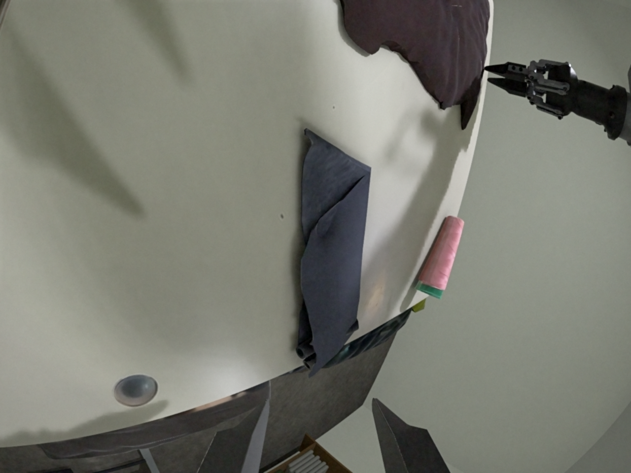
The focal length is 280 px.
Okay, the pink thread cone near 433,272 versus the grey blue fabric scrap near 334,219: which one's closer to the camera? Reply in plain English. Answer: Closer: the grey blue fabric scrap
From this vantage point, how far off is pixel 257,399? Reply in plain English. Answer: Looks like 1.066 meters.
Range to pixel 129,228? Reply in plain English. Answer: About 0.093 meters.
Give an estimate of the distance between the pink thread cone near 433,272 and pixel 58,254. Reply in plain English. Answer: It's about 0.349 meters.
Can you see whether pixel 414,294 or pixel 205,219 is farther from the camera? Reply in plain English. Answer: pixel 414,294
